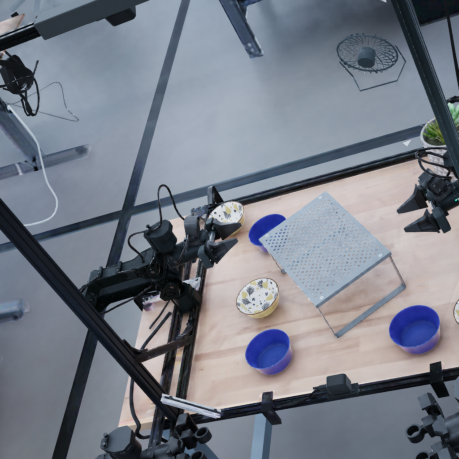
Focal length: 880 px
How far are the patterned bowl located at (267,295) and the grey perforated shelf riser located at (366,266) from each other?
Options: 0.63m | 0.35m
0.35m
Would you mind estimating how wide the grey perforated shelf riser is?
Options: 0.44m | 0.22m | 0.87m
0.22m
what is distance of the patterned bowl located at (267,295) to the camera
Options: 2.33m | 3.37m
2.33m
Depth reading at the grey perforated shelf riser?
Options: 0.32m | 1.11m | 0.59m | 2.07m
2.07m
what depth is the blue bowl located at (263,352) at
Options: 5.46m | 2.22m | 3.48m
2.22m
